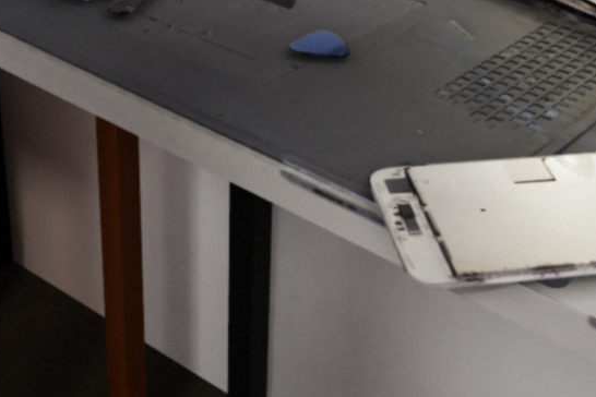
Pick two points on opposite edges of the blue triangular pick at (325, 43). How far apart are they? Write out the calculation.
Real size ≈ 2.7 cm
Endpoints: (295, 40), (348, 46)
Size in the image = √((348 - 295)² + (46 - 40)²) = 53 px
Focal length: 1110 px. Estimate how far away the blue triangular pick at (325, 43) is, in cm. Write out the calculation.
Distance from the camera = focal length · real size / size in the image = 1110 · 2.7 / 53 = 56.5 cm
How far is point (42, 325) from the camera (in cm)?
154.6
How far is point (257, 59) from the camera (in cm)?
54.9
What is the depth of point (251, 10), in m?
0.604
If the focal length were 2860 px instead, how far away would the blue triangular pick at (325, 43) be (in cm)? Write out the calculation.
Distance from the camera = focal length · real size / size in the image = 2860 · 2.7 / 53 = 145.7 cm
